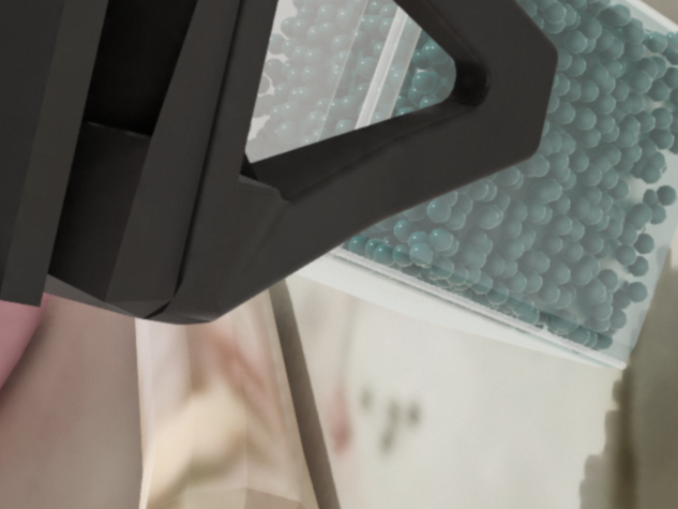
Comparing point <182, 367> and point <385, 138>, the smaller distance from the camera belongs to point <385, 138>.
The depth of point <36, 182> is 457 mm.
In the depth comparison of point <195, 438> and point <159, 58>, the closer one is point <159, 58>.
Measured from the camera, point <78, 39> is 458 mm away.
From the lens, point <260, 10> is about 478 mm away.
